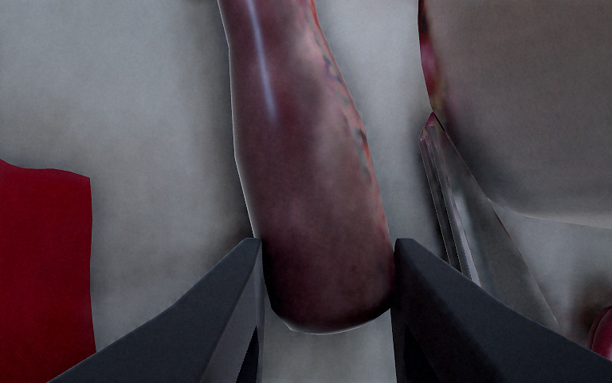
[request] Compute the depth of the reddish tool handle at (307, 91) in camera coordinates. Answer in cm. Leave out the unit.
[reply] 9.4
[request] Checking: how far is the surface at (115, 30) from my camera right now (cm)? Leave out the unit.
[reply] 10.8
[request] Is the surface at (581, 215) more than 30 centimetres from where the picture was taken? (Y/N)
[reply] N
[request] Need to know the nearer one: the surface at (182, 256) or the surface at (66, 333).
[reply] surface at (66, 333)
